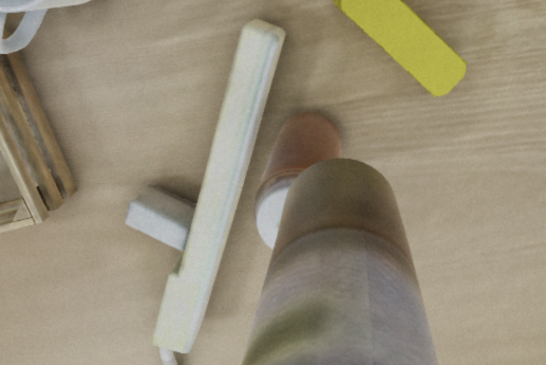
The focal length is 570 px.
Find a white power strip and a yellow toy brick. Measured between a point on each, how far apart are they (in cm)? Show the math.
White power strip: pixel (209, 213), depth ≈ 41.6 cm
Yellow toy brick: pixel (437, 75), depth ≈ 37.0 cm
Gap in the image plane ≈ 18.2 cm
Depth gap = 41.6 - 37.0 = 4.6 cm
Straight-line distance = sqrt(gap in the image plane^2 + depth gap^2) = sqrt(18.2^2 + 4.6^2) = 18.8 cm
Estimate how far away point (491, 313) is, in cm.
50.2
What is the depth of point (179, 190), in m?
0.464
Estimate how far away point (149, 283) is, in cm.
49.5
